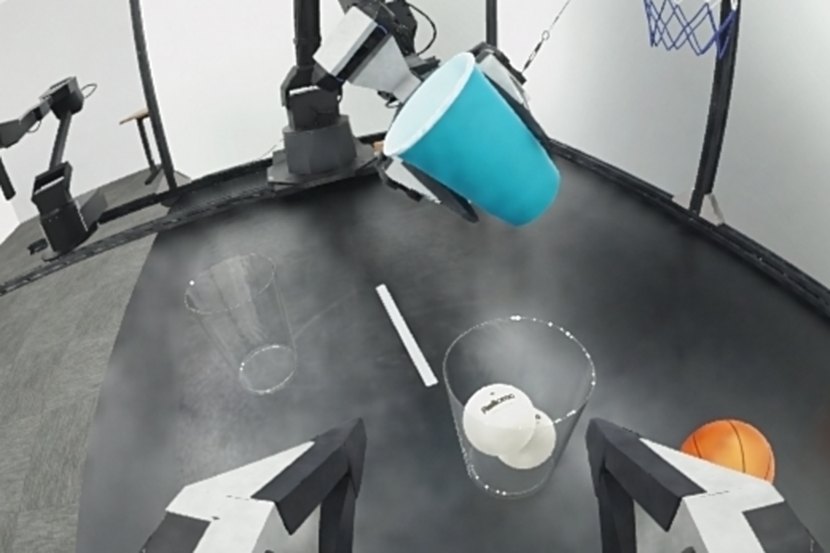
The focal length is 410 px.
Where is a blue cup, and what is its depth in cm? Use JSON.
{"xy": [489, 144], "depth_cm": 25.5}
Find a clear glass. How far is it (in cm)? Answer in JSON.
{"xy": [246, 322], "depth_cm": 25.3}
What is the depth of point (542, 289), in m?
0.406
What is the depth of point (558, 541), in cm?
20.5
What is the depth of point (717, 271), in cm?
42.0
